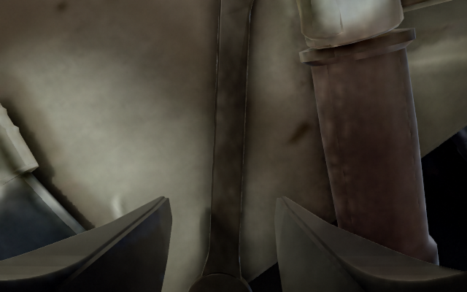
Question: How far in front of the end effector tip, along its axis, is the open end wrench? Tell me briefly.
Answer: Still 5.6 cm.

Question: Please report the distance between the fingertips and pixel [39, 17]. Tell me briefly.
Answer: Around 10.0 cm to pixel [39, 17].

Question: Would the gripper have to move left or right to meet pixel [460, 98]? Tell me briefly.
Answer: Right, that's it.

